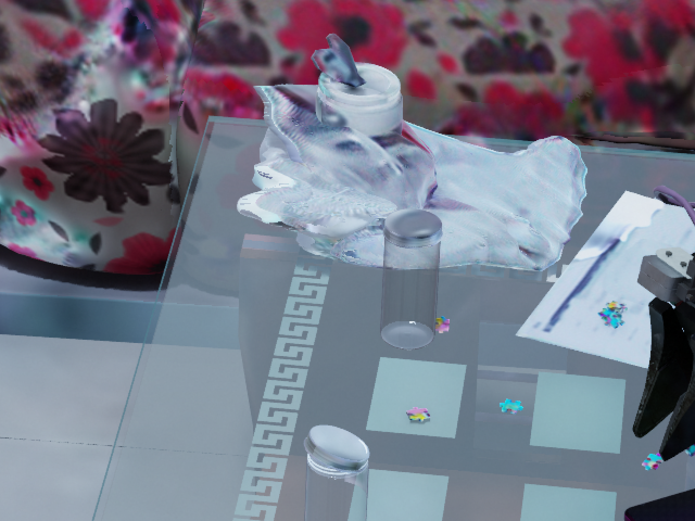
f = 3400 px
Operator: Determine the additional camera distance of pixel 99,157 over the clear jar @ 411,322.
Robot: 0.64 metres
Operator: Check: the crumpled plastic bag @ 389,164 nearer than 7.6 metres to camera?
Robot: yep
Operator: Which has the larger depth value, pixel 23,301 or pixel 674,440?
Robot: pixel 23,301
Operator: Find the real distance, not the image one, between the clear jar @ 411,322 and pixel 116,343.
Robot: 0.88 metres
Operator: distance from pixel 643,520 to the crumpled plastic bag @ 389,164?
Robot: 0.50 metres
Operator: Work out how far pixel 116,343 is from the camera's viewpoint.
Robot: 3.91 metres
